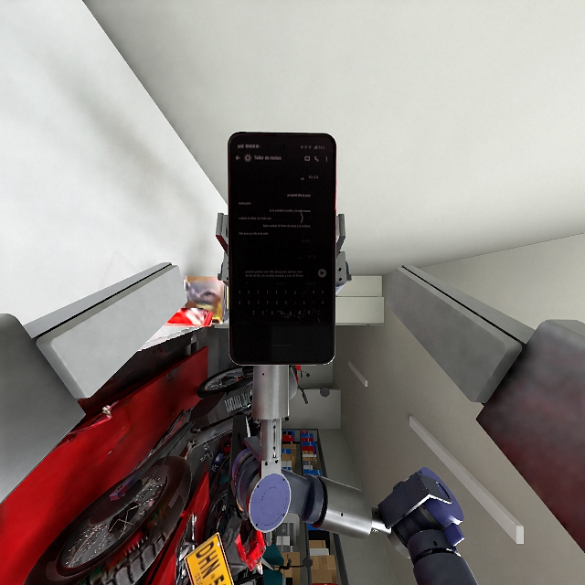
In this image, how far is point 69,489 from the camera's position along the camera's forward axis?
96.5 centimetres

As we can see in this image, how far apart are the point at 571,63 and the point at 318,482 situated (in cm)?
82.2

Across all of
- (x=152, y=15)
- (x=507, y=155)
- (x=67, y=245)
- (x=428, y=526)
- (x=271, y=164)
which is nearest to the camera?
(x=271, y=164)

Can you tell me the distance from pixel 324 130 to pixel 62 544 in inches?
73.40

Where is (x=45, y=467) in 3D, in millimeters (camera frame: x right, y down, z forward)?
(-1096, 776, 871)

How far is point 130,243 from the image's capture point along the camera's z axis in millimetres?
277

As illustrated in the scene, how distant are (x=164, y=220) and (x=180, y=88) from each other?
0.213 meters

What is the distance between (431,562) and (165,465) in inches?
52.24

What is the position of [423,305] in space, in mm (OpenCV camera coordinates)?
(42, 4, 63)

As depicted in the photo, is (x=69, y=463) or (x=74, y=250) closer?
(x=74, y=250)

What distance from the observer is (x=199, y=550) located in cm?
64.0

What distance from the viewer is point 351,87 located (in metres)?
0.319

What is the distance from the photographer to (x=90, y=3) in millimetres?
228

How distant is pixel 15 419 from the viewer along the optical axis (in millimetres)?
36

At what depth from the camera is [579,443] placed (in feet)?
0.101

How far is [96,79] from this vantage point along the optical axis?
229 millimetres

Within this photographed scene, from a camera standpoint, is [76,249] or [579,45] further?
[579,45]
